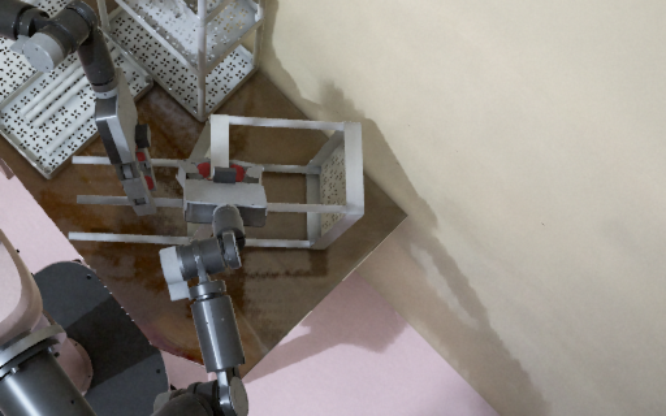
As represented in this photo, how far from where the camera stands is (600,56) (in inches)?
60.06

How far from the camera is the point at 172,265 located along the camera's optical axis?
180.8cm

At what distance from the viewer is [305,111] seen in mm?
2615

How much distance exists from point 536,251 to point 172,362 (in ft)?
4.410

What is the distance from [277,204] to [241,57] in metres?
0.558

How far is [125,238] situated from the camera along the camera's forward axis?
2.406 meters

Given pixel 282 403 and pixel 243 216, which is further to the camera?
pixel 282 403

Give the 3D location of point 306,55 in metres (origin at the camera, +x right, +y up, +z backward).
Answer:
(-0.055, 0.316, -2.352)

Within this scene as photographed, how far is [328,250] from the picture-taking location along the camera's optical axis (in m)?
2.532

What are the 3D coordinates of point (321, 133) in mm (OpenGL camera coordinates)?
(-25, 171, -2602)

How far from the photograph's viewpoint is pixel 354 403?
319.5 centimetres

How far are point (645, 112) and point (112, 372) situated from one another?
5.813 ft

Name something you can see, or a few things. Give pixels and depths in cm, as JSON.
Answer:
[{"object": "tall white shelf rack", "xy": [204, 16], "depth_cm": 202.2}, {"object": "white tray", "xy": [21, 91], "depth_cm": 253.5}, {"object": "light grey rod", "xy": [94, 198], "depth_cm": 210.6}]

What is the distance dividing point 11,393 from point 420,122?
3.092 feet

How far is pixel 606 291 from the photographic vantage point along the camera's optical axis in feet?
6.759

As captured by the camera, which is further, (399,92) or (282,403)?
(282,403)

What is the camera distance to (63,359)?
8.018ft

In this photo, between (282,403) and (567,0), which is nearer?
(567,0)
